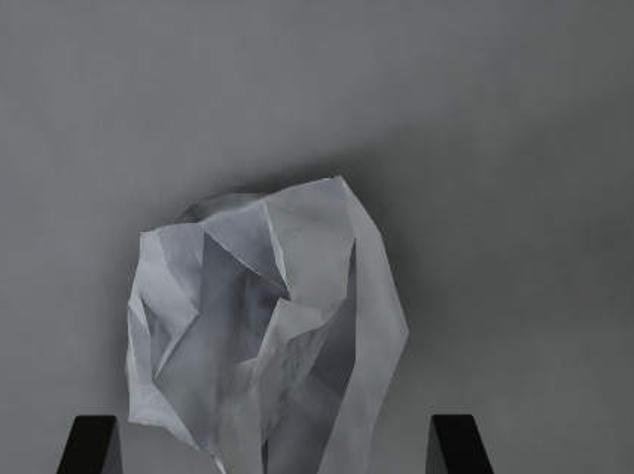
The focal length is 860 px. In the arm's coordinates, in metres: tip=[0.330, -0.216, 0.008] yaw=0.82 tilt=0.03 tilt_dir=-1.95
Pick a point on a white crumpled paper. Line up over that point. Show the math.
White crumpled paper: at (225, 358)
Going straight down, the gripper lands at: (276, 399)
Error right in the image ~ -0.011 m
Error up in the image ~ -0.001 m
Image right, in the arm's axes = (cos(yaw), sin(yaw)) = (cos(0.82), sin(0.82)) = (0.682, 0.731)
Image up, in the arm's axes = (-sin(yaw), cos(yaw)) = (-0.731, 0.682)
Move = error right * image right + error up * image up = -0.011 * (0.682, 0.731) + (-0.001) * (-0.731, 0.682) = (-0.007, -0.009) m
Target = tip + move = (0.330, -0.216) + (-0.007, -0.009) = (0.323, -0.225) m
Distance to move = sqrt((-0.007)**2 + (-0.009)**2) = 0.011 m
Lined up to begin with (within 0.02 m)? 0.011 < 0.02, so yes
